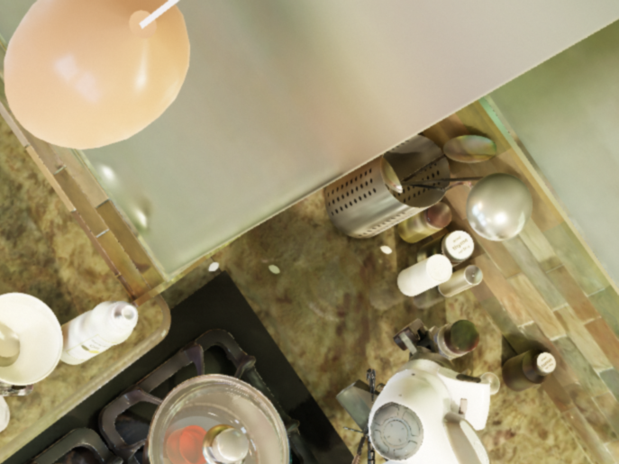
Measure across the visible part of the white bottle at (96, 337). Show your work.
True size ≈ 5.2 cm
Edge pixels: (84, 312), (104, 351)
Size in the image = sqrt((104 - 84)^2 + (351 - 312)^2) = 44 px
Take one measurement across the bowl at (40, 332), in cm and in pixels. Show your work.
True size ≈ 11.1 cm
Edge pixels: (17, 293), (17, 384)
Size in the image = 384 - 293 = 91 px
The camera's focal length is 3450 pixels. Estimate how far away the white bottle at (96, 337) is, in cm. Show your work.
Distance = focal length * true size / size in the image = 3450 * 5.2 / 44 = 407.7 cm
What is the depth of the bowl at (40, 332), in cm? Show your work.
Distance = focal length * true size / size in the image = 3450 * 11.1 / 91 = 420.8 cm
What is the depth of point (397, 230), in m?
4.652
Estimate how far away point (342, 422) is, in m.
4.563
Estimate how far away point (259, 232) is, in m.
4.576
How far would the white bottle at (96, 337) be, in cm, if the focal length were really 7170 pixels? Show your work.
Distance = focal length * true size / size in the image = 7170 * 5.2 / 44 = 847.4 cm
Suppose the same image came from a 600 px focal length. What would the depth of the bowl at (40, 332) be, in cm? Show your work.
Distance = focal length * true size / size in the image = 600 * 11.1 / 91 = 73.2 cm
